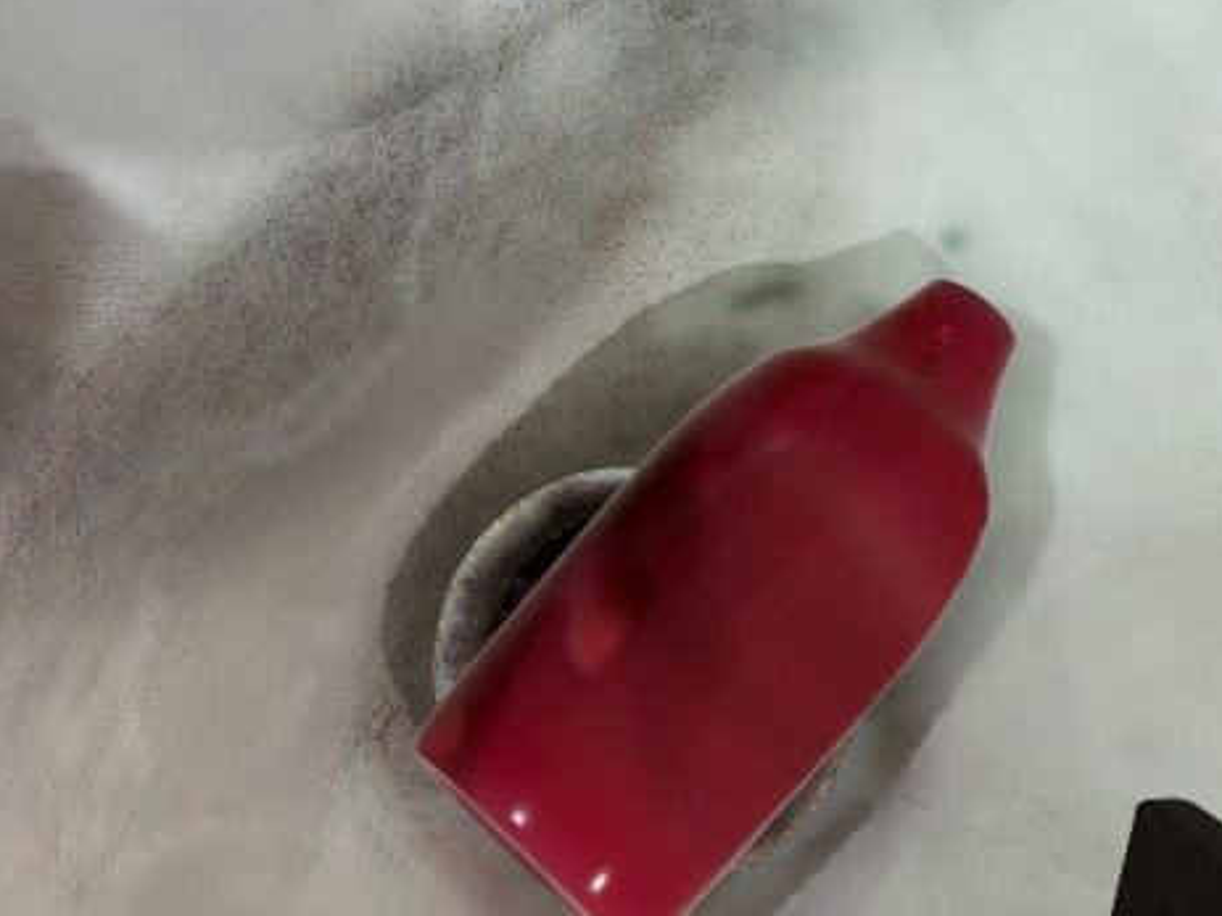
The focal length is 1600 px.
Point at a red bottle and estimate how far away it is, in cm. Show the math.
Location: (703, 703)
Edges: (515, 860), (997, 309)
Span in pixels = √((997 - 515)² + (860 - 309)²) = 732 px
True span ≈ 18.0 cm
Distance = focal length × true span / span in pixels = 1600 × 18.0 / 732 = 39.3 cm
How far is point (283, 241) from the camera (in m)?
0.294
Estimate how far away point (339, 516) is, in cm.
42.2
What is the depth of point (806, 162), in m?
0.427
